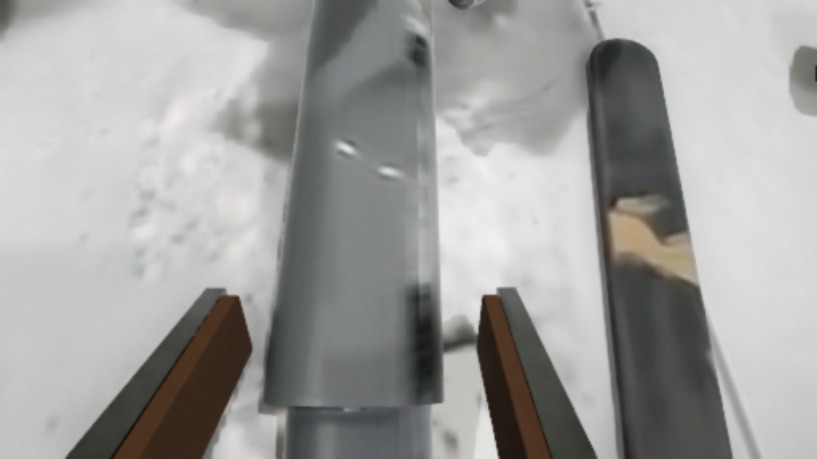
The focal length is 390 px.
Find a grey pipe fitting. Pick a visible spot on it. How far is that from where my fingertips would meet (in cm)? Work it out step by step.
Where the fingertips would meet: at (362, 322), depth ≈ 8.0 cm
Grey pipe fitting: at (383, 207), depth ≈ 6.9 cm
Ahead = object depth - fingertip depth = 6.9 - 8.0 = -1.1 cm
Right of the fingertips ≈ 0.5 cm
Down from the fingertips ≈ -2.3 cm
Distance = sqrt(ahead^2 + right^2 + down^2) = sqrt((-1.1)^2 + 0.5^2 + (-2.3)^2) = 2.6 cm
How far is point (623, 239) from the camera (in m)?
0.10
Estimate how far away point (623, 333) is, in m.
0.09
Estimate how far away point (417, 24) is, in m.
0.09
